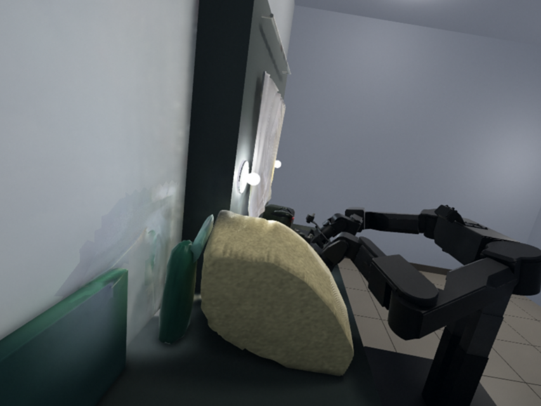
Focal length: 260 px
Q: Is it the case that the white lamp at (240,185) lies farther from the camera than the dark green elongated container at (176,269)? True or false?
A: true
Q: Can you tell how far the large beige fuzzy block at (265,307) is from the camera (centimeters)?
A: 53 cm
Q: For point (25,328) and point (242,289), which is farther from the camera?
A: point (242,289)
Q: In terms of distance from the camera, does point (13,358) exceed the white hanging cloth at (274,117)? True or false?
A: false
